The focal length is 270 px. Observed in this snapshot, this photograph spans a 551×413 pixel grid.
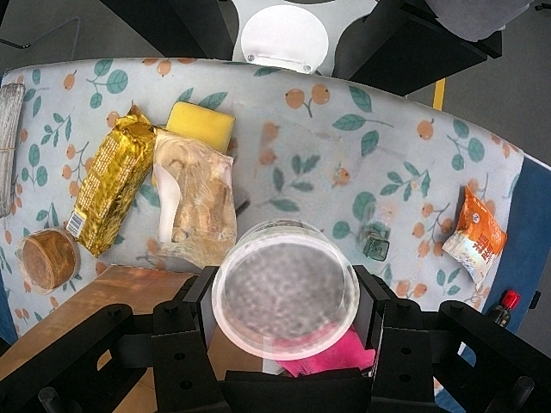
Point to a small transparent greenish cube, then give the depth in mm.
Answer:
(373,252), 294 mm

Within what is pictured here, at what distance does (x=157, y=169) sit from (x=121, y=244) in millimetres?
155

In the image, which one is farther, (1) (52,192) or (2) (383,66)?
(2) (383,66)

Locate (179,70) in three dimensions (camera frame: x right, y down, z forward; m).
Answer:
(-0.112, -0.158, 0.275)

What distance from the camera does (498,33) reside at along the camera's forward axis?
243mm

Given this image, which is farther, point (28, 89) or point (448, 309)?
point (28, 89)

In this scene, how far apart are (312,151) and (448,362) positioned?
25.3 centimetres

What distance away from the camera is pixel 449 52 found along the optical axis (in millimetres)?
300

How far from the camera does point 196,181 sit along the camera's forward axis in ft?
0.79

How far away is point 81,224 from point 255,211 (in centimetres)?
20.8

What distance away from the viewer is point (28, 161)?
291 millimetres

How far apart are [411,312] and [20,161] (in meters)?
0.51

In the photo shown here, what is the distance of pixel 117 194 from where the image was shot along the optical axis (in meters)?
0.25

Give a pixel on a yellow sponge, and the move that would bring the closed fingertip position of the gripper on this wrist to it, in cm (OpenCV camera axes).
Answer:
[209,120], offset (-7.1, -12.5, 14.1)

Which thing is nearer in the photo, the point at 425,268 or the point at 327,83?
the point at 327,83

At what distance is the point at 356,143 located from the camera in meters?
0.29

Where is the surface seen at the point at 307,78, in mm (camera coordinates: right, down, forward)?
(36, -143, 279)

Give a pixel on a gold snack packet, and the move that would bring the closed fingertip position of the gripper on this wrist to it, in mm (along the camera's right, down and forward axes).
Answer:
(104, 202), offset (-190, -41, 134)

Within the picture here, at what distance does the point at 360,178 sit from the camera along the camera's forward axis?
29.8cm

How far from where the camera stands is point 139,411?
11.0 cm
